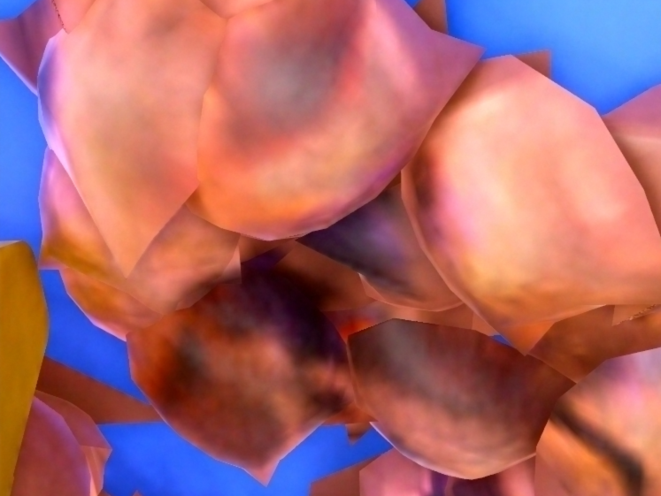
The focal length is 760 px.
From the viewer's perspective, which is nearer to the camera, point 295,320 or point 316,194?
point 316,194

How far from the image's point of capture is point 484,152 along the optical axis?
0.08 meters

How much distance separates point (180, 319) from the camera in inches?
3.73

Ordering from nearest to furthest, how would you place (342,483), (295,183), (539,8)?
(295,183)
(539,8)
(342,483)

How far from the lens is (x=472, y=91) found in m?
0.08

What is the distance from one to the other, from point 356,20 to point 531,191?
2.4 centimetres

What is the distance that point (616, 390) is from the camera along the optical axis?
0.09 m

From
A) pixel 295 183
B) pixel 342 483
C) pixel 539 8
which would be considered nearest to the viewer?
pixel 295 183

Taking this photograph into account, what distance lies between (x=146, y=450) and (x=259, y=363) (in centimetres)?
6.0

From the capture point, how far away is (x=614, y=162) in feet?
0.25

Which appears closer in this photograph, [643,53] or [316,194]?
[316,194]

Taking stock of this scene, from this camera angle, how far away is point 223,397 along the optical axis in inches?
3.72

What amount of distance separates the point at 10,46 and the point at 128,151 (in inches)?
0.96

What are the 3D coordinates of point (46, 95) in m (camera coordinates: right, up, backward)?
(-0.028, 0.015, -0.075)

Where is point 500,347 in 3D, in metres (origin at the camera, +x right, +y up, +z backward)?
(0.022, -0.013, -0.097)

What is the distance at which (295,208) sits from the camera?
0.07 metres

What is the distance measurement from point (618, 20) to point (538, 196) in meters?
0.03

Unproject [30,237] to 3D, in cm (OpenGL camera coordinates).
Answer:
(-4.6, 0.2, -11.6)

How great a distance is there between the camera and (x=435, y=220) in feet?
0.27

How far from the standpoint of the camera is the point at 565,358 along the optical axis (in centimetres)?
9.6

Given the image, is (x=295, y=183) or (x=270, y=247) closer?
(x=295, y=183)
